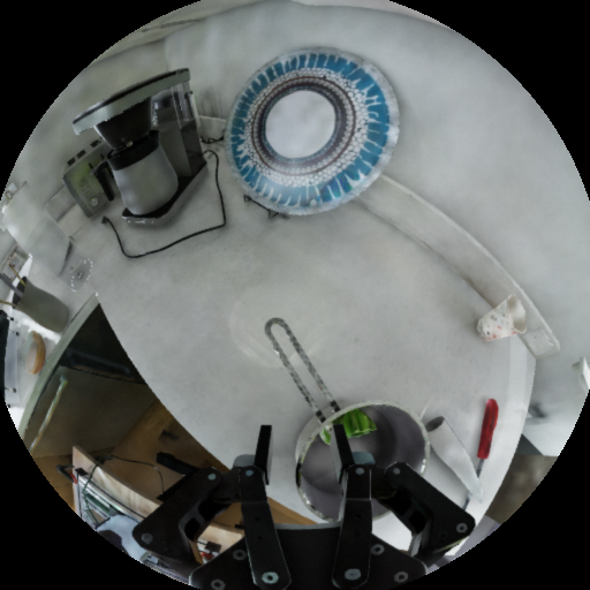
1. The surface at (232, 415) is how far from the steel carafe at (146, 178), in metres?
0.502 m.
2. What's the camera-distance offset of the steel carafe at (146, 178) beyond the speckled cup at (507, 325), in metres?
0.058 m.
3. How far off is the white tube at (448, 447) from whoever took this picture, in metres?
0.231 m.
